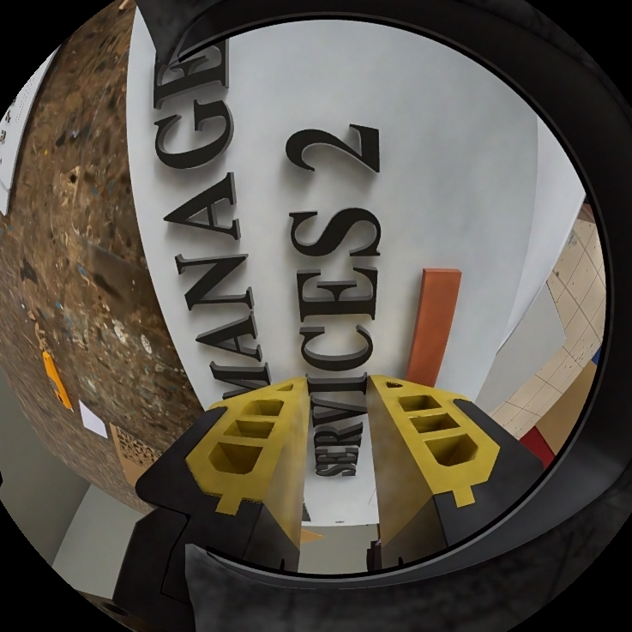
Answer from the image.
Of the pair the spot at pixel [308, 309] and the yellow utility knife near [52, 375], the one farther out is the yellow utility knife near [52, 375].
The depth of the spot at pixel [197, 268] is 2.9 inches.
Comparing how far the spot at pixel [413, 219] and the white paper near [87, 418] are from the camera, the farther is the white paper near [87, 418].
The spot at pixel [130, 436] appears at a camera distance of 11.6 inches.
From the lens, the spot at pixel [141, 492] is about 1.2 inches away.
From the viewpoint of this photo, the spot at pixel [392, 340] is 3.3 inches away.
